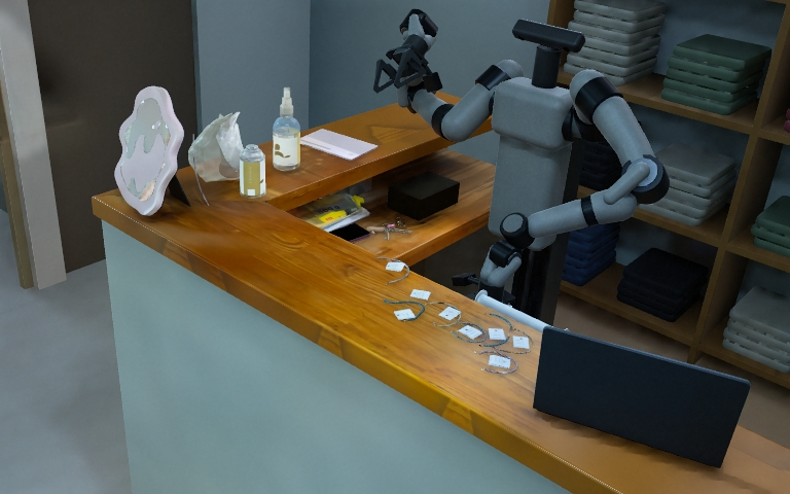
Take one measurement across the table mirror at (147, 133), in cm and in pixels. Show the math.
Actual span ~ 30.1 cm
Endpoints: (144, 88), (154, 214)
Apparent span = sqrt((154 - 144)**2 + (214 - 88)**2) = 126 px
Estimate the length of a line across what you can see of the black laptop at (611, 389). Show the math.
Actual span ~ 29.9 cm
Endpoints: (538, 368), (736, 425)
Apparent span = sqrt((736 - 538)**2 + (425 - 368)**2) = 206 px
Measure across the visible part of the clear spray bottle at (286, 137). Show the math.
Actual span ~ 13.9 cm
Endpoints: (286, 118), (286, 170)
Apparent span = 170 - 118 = 52 px
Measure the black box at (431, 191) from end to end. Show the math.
Actual span ~ 22.9 cm
Endpoints: (391, 209), (457, 181)
Apparent span = sqrt((457 - 391)**2 + (209 - 181)**2) = 72 px
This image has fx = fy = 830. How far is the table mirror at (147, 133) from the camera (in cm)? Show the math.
Depth = focal length * actual span / apparent span = 830 * 30.1 / 126 = 198.3 cm
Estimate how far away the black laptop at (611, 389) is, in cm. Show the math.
Depth = focal length * actual span / apparent span = 830 * 29.9 / 206 = 120.5 cm
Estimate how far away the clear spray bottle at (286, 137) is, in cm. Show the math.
Depth = focal length * actual span / apparent span = 830 * 13.9 / 52 = 221.9 cm
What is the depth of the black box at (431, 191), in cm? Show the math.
Depth = focal length * actual span / apparent span = 830 * 22.9 / 72 = 264.0 cm
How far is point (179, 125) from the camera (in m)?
1.834
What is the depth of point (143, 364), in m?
2.146
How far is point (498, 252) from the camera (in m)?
1.779
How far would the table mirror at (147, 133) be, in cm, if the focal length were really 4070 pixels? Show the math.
Depth = focal length * actual span / apparent span = 4070 * 30.1 / 126 = 972.3 cm
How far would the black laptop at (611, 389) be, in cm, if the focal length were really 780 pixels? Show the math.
Depth = focal length * actual span / apparent span = 780 * 29.9 / 206 = 113.2 cm
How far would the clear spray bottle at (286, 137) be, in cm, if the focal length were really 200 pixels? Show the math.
Depth = focal length * actual span / apparent span = 200 * 13.9 / 52 = 53.5 cm
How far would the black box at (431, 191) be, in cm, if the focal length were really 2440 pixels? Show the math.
Depth = focal length * actual span / apparent span = 2440 * 22.9 / 72 = 776.1 cm
